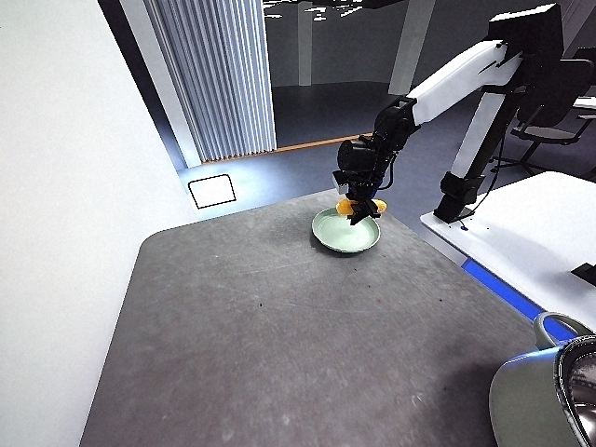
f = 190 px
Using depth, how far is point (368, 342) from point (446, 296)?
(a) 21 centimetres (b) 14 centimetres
a
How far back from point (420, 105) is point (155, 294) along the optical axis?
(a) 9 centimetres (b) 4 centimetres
a
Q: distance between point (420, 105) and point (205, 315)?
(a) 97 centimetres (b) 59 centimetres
b
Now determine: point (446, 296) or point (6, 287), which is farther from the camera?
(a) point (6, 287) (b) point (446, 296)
b
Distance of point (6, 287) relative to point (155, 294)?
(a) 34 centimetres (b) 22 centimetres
b
